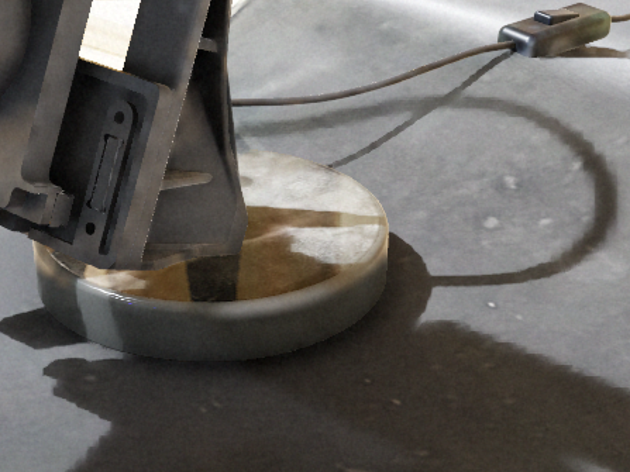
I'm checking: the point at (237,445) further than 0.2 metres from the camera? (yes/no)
Yes.
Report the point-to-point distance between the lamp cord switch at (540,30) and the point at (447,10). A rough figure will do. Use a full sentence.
The straight-line distance between the lamp cord switch at (540,30) and the point at (447,10) is 0.07 metres.
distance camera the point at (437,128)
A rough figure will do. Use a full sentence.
The photo places the point at (437,128) at a depth of 0.62 metres.
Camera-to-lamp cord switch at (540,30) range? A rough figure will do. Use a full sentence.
The distance from the camera to the lamp cord switch at (540,30) comes out to 0.66 metres.
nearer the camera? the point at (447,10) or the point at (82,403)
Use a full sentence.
In the comparison between the point at (447,10) and the point at (82,403), the closer to the camera is the point at (82,403).
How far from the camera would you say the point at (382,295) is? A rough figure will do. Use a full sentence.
From the viewpoint of this photo, the point at (382,295) is 0.53 metres away.
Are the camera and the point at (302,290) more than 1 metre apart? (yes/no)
No.
